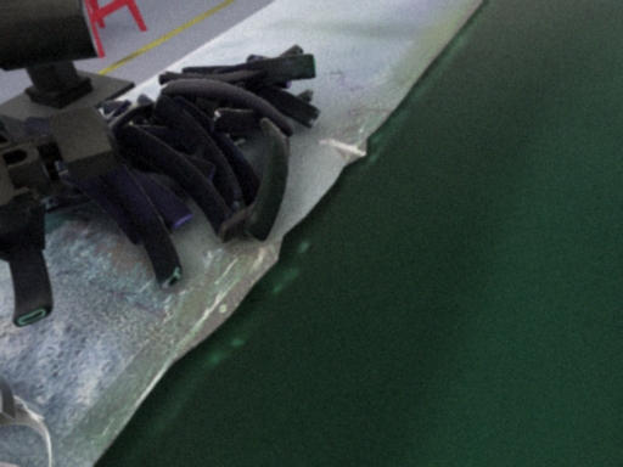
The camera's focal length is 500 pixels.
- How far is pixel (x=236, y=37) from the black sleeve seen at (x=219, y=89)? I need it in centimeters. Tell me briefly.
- Pixel (x=236, y=37) and the black sleeve seen at (x=219, y=89) are 35.5cm apart.
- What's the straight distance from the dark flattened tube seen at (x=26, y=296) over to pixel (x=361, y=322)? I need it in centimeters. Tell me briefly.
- As the crow flies, the dark flattened tube seen at (x=26, y=296) to pixel (x=361, y=322) is 24.8cm.
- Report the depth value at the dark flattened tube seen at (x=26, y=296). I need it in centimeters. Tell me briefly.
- The distance from the camera to the dark flattened tube seen at (x=26, y=296) is 36.3cm.
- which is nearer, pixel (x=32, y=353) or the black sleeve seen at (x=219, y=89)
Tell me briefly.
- Of pixel (x=32, y=353) and the black sleeve seen at (x=219, y=89), nearest the camera position is pixel (x=32, y=353).
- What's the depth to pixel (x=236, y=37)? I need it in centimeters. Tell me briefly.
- From where the picture was taken, pixel (x=236, y=37) is about 80.1cm away.
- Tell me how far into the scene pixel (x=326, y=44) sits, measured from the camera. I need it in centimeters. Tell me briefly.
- Relative to the camera, pixel (x=326, y=44) sits at a depth of 74.4cm.
